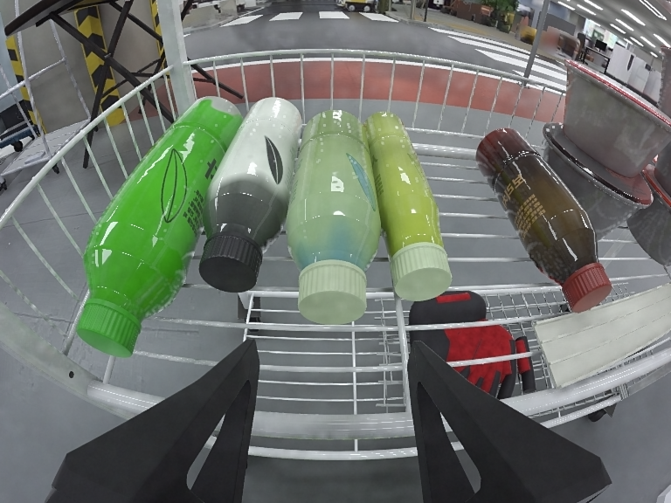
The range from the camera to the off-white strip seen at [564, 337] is 14.2 centimetres.
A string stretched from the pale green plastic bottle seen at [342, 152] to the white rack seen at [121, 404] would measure 19.0 centimetres.
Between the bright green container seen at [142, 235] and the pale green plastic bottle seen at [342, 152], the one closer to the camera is the bright green container.
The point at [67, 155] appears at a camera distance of 108.3 centimetres.
